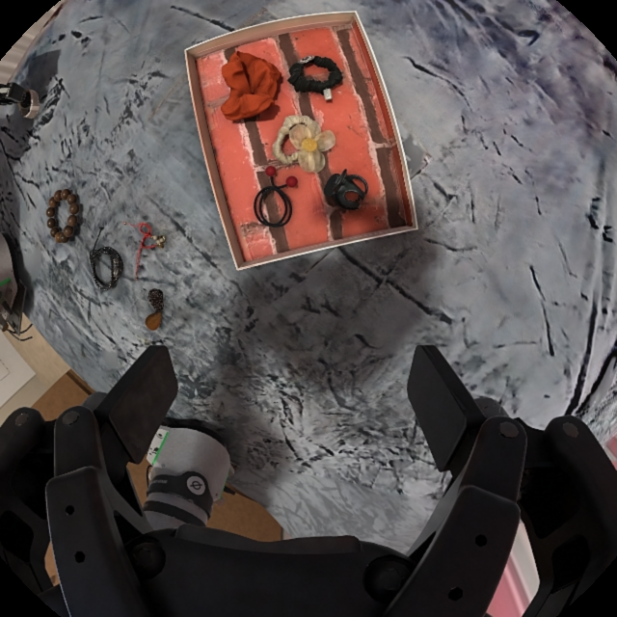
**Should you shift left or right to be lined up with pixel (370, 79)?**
right

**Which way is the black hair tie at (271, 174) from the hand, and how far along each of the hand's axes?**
1.6 inches to the left, 3.5 inches up and 10.4 inches forward

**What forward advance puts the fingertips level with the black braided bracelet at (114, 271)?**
about 10.1 inches

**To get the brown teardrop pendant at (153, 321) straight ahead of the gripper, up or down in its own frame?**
down

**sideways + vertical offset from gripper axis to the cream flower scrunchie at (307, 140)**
0.2 inches to the right and 5.1 inches up

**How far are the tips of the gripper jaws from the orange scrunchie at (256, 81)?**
about 13.4 inches

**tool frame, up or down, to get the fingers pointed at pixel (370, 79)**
up

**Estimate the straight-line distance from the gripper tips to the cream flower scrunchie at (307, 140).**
about 11.4 inches

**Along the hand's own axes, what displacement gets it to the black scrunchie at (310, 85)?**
0.4 inches to the right, 8.3 inches up and 10.5 inches forward

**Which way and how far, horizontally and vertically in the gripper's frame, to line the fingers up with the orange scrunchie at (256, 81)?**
2.3 inches to the left and 8.5 inches up

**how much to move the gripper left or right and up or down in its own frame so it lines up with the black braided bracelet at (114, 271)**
11.7 inches to the left and 1.1 inches down

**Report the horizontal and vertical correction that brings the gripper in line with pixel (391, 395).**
6.1 inches to the right and 10.3 inches down

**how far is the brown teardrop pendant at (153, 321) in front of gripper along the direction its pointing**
about 10.3 inches

